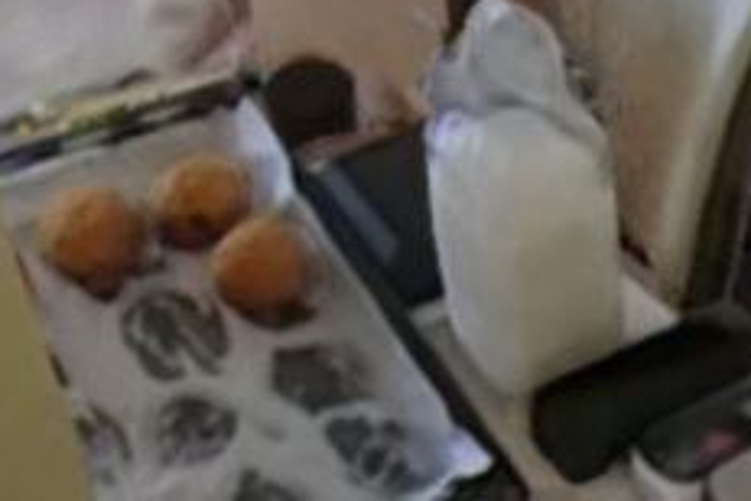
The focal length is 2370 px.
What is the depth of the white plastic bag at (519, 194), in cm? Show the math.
True span ≈ 9.0 cm
Edges: (432, 203), (613, 185)
Apparent span = sqrt((613 - 432)^2 + (203 - 185)^2) = 182 px
Depth = focal length * true span / apparent span = 2370 * 9.0 / 182 = 117.2 cm
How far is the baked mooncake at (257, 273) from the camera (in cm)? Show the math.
True span ≈ 5.9 cm
Edges: (212, 273), (324, 273)
Apparent span = 324 - 212 = 112 px
Depth = focal length * true span / apparent span = 2370 * 5.9 / 112 = 124.8 cm
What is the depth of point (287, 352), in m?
1.239
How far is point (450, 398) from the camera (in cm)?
117.6
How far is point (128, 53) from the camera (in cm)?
182.5
